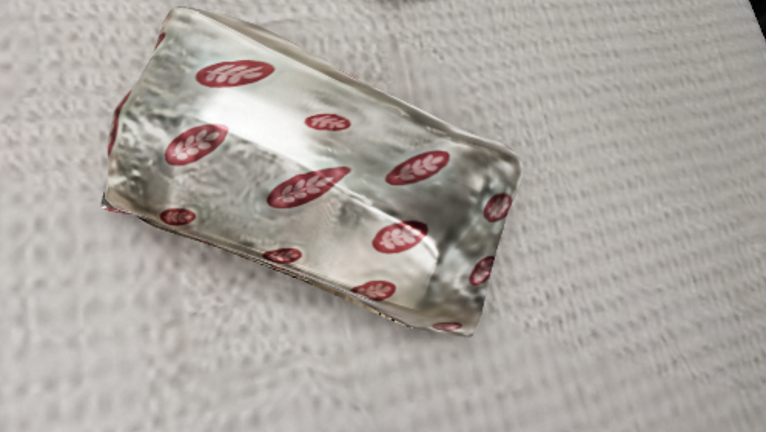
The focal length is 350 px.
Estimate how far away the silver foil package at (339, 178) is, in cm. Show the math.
True span ≈ 14.3 cm
Opposite edges: (125, 95), (499, 240)
Span in the image = √((499 − 125)² + (240 − 95)²) = 401 px
Distance from the camera = focal length × true span / span in the image = 350 × 14.3 / 401 = 12.5 cm
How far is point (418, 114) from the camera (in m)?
0.143
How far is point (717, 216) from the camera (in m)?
0.201
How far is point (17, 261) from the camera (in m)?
0.131
